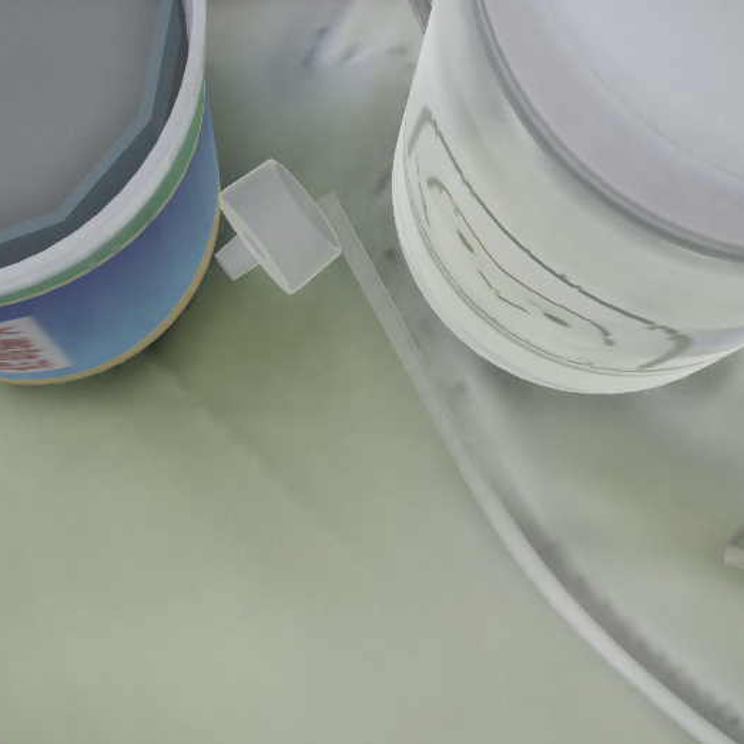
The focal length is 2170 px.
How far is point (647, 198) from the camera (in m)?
0.206
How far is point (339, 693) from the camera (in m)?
0.356
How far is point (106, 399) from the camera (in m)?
0.360
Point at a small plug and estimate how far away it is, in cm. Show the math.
Location: (277, 243)
Opposite edges: (229, 186), (306, 282)
Size in pixels = sqrt((306 - 229)**2 + (282 - 186)**2) = 123 px
True size ~ 2.0 cm
Depth = focal length * true size / size in pixels = 2170 * 2.0 / 123 = 35.3 cm
